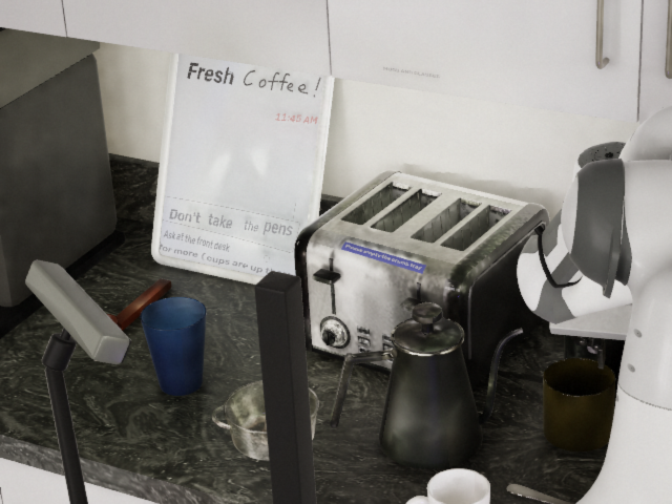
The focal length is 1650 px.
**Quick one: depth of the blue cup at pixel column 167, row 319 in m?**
about 2.29 m

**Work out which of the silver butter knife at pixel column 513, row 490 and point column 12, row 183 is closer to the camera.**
the silver butter knife at pixel column 513, row 490

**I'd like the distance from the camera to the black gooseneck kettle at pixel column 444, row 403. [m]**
about 2.07 m

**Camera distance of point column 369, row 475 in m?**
about 2.09 m

